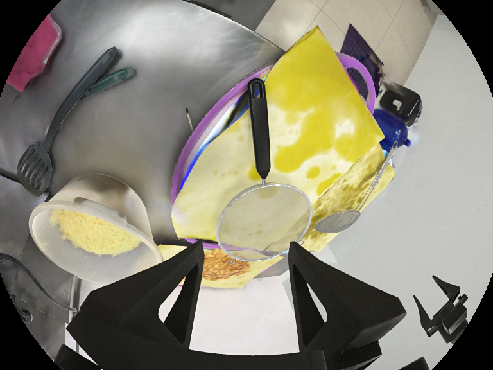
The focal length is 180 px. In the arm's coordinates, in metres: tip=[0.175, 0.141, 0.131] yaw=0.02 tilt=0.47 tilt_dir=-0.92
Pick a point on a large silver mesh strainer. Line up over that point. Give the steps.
Large silver mesh strainer: at (277, 221)
Going straight down, the gripper lands at: (210, 126)
Offset right in the image ≈ 0.119 m
Offset up in the image ≈ -0.242 m
Image right, in the arm's axes = (cos(yaw), sin(yaw)) = (cos(0.02), sin(0.02)) = (1.000, 0.020)
Image up, in the arm's axes = (-sin(yaw), cos(yaw)) = (-0.020, 1.000)
Move = offset right * image right + offset up * image up = 0.119 * (1.000, 0.020) + (-0.242) * (-0.020, 1.000) = (0.124, -0.240) m
Target = tip + move = (0.175, 0.141) + (0.124, -0.240) = (0.299, -0.099) m
Length of the move = sqrt(0.124^2 + (-0.240)^2) = 0.270 m
Lined up before moving (within 0.02 m)? 0.270 >= 0.02, so no
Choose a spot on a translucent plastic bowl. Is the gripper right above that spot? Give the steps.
Translucent plastic bowl: at (103, 271)
Going straight down, the gripper lands at: (210, 126)
Offset right in the image ≈ -0.315 m
Offset up in the image ≈ -0.235 m
Image right, in the arm's axes = (cos(yaw), sin(yaw)) = (cos(0.02), sin(0.02)) = (1.000, 0.020)
Image up, in the arm's axes = (-sin(yaw), cos(yaw)) = (-0.020, 1.000)
Move = offset right * image right + offset up * image up = -0.315 * (1.000, 0.020) + (-0.235) * (-0.020, 1.000) = (-0.310, -0.241) m
Target = tip + move = (0.175, 0.141) + (-0.310, -0.241) = (-0.135, -0.100) m
Length of the move = sqrt((-0.310)^2 + (-0.241)^2) = 0.393 m
Lined up (within 0.02 m)? 0.393 >= 0.02, so no
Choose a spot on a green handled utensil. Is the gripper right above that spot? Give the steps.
Green handled utensil: at (94, 89)
Going straight down, the gripper lands at: (210, 126)
Offset right in the image ≈ -0.154 m
Offset up in the image ≈ 0.093 m
Image right, in the arm's axes = (cos(yaw), sin(yaw)) = (cos(0.02), sin(0.02)) = (1.000, 0.020)
Image up, in the arm's axes = (-sin(yaw), cos(yaw)) = (-0.020, 1.000)
Move = offset right * image right + offset up * image up = -0.154 * (1.000, 0.020) + 0.093 * (-0.020, 1.000) = (-0.156, 0.090) m
Target = tip + move = (0.175, 0.141) + (-0.156, 0.090) = (0.019, 0.231) m
Length of the move = sqrt((-0.156)^2 + 0.090^2) = 0.180 m
Lined up (within 0.02 m)? 0.180 >= 0.02, so no
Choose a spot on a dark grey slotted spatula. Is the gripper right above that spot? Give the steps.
Dark grey slotted spatula: at (86, 84)
Going straight down, the gripper lands at: (210, 126)
Offset right in the image ≈ -0.162 m
Offset up in the image ≈ 0.105 m
Image right, in the arm's axes = (cos(yaw), sin(yaw)) = (cos(0.02), sin(0.02)) = (1.000, 0.020)
Image up, in the arm's axes = (-sin(yaw), cos(yaw)) = (-0.020, 1.000)
Move = offset right * image right + offset up * image up = -0.162 * (1.000, 0.020) + 0.105 * (-0.020, 1.000) = (-0.164, 0.102) m
Target = tip + move = (0.175, 0.141) + (-0.164, 0.102) = (0.011, 0.243) m
Length of the move = sqrt((-0.164)^2 + 0.102^2) = 0.193 m
Lined up (within 0.02 m)? 0.193 >= 0.02, so no
